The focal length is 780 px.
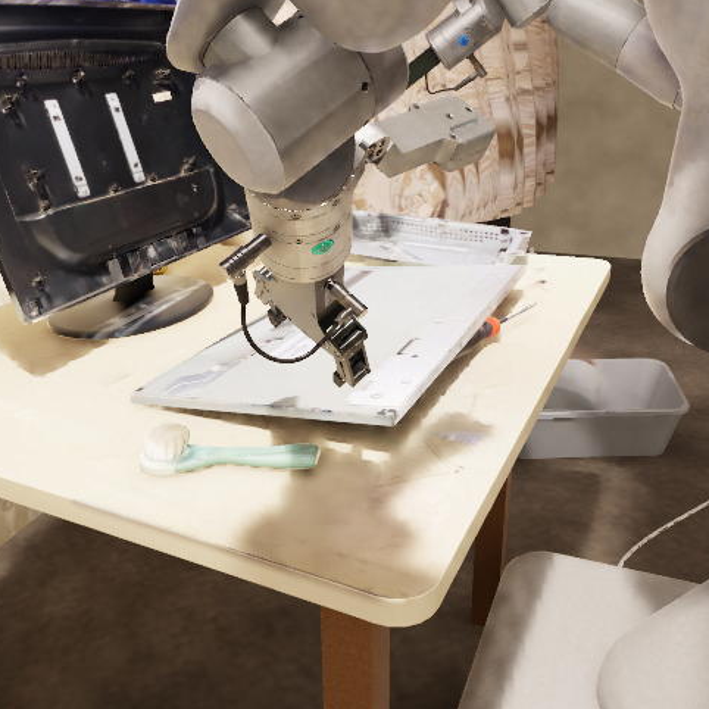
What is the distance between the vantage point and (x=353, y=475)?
601mm

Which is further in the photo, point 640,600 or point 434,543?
point 640,600

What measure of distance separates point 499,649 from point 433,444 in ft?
1.268

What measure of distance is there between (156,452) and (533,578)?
612 mm

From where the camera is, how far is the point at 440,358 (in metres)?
0.710

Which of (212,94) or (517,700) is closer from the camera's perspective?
(212,94)

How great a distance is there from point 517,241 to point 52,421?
70.3 cm

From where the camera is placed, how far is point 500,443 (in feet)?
2.124

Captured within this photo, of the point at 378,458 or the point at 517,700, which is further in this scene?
the point at 517,700

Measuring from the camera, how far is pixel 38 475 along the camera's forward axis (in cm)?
60.3

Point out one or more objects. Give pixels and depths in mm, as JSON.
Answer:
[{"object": "black monitor casing", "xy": [97, 228], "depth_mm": 840}, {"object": "green handled brush", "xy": [177, 450], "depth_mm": 603}]

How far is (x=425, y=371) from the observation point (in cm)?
68.3

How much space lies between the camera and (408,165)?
452 millimetres

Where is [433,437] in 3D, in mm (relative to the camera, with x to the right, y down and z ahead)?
(66, 70, 657)

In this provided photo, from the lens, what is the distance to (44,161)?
2.748 feet

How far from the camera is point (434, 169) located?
190.0 centimetres

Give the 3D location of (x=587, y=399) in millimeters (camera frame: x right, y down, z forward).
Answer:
(605, 116, 2050)

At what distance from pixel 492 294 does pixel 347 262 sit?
340 millimetres
